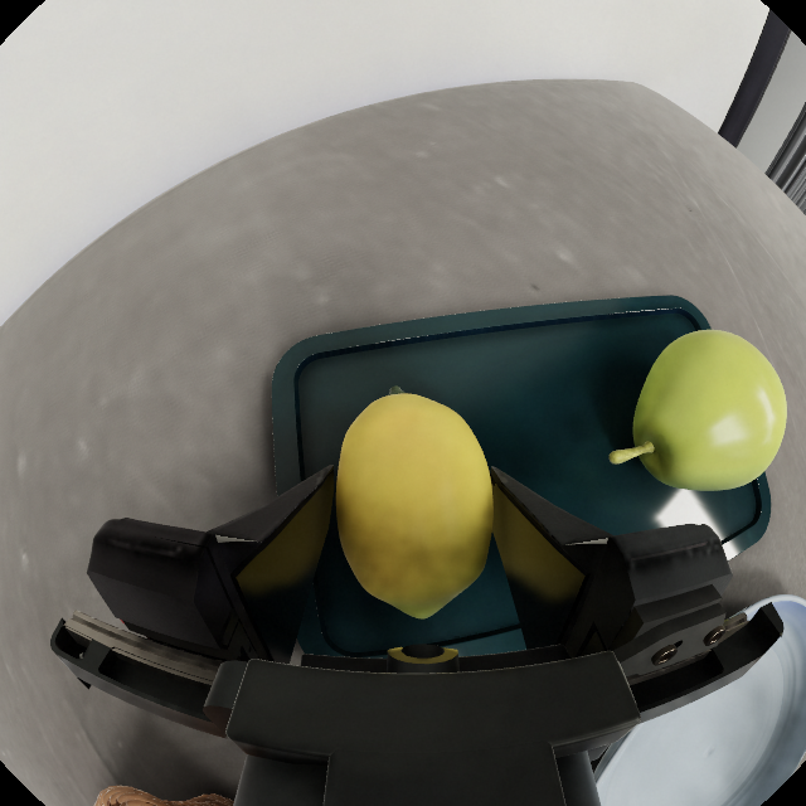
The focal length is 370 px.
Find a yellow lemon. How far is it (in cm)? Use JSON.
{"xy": [398, 520], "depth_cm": 9.9}
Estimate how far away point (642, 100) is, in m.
0.351
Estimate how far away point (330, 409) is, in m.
0.171
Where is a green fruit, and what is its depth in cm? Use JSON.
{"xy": [697, 413], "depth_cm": 10.7}
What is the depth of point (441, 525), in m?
0.099
